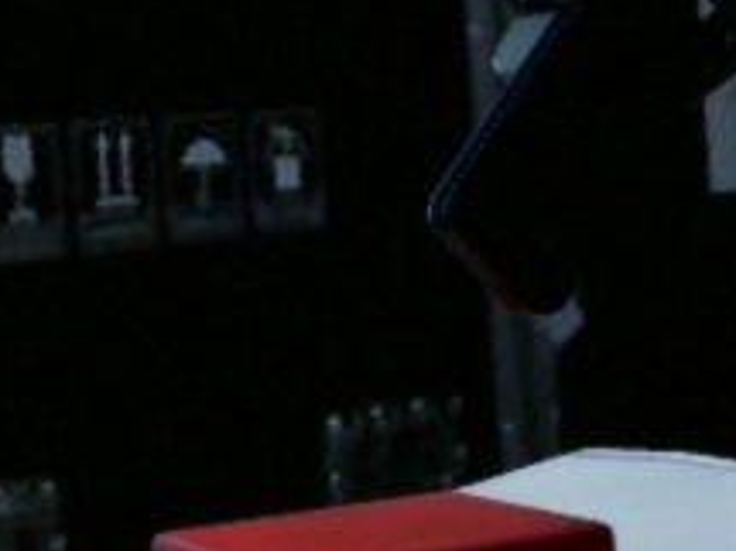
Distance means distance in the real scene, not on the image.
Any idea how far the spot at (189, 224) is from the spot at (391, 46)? Approximately 0.27 m.
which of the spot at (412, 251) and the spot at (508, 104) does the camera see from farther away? The spot at (412, 251).
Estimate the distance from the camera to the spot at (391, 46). Approximately 2.00 m.
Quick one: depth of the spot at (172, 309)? Approximately 1.83 m.
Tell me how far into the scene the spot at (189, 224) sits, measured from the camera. Approximately 1.84 m.
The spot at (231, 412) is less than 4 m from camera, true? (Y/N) Y.
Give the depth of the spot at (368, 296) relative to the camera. Approximately 1.98 m.
